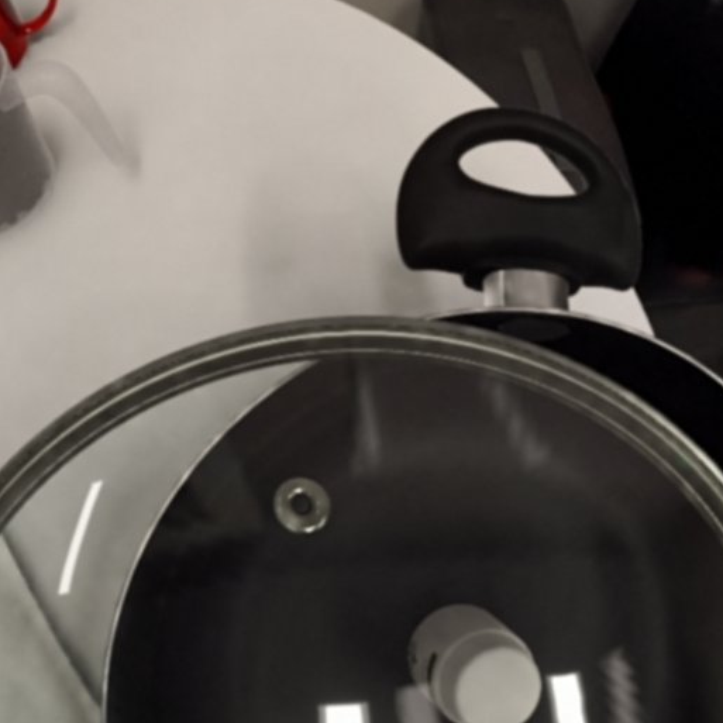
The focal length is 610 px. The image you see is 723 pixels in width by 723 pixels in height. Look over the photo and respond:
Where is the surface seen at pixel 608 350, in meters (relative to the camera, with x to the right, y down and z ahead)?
(0.080, -0.006, 0.189)

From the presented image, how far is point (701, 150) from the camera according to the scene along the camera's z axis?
2.187ft

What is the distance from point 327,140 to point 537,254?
16.8 cm

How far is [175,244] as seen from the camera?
0.288 m

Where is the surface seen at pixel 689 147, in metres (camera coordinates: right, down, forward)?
(0.418, -0.298, 0.690)

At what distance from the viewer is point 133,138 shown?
1.008 feet

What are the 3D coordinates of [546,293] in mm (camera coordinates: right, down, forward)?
(55, -22, 180)

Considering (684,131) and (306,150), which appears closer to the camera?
(306,150)

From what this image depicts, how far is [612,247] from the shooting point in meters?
0.184

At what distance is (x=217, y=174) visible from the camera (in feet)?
0.988

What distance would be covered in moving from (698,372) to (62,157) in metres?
0.321

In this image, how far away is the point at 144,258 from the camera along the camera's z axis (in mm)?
285

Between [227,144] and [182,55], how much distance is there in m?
0.081

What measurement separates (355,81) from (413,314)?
0.148 meters

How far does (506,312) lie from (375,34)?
0.818 feet

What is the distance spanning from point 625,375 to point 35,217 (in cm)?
29.0

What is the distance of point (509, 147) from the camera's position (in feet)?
1.042

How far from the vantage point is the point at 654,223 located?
0.800 m

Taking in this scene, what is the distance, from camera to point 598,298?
0.962ft
